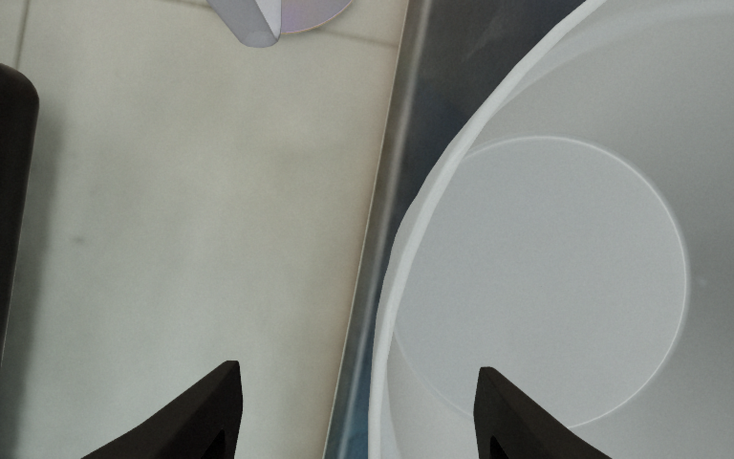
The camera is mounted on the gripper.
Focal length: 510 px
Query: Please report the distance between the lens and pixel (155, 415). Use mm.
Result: 84 millimeters
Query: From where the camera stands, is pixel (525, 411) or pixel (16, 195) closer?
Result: pixel (525, 411)
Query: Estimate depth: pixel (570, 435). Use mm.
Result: 80 millimeters
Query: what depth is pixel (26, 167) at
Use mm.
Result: 374 millimeters
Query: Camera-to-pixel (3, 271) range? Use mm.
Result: 368 millimeters
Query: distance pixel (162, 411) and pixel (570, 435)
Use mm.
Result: 66 millimeters
